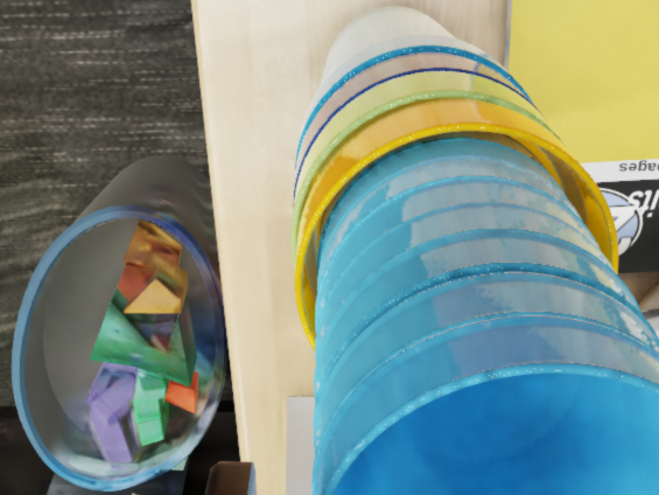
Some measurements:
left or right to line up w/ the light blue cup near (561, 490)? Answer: Right
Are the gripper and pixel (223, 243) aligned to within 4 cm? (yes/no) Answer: No
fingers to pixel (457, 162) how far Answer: 8.8 cm
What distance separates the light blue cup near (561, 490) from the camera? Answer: 20.8 cm
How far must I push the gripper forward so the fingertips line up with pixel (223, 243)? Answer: 33.9 cm
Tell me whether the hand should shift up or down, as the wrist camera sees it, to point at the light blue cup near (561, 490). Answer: Down
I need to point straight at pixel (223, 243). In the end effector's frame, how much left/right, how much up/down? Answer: Left 8.1 cm, down 2.4 cm
